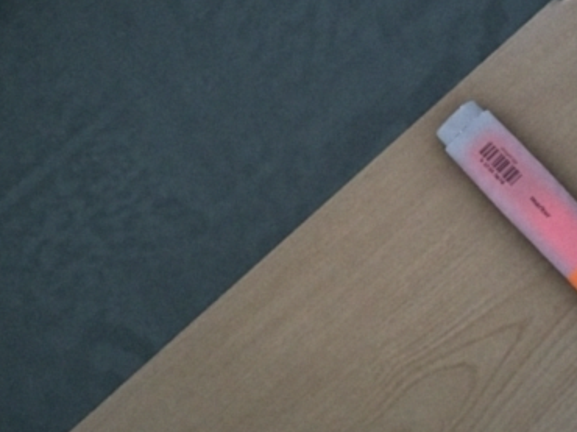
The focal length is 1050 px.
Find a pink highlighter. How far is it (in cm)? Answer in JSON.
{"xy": [490, 142], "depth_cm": 44.8}
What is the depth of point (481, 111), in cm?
45.3
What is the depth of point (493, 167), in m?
0.447
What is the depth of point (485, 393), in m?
0.449
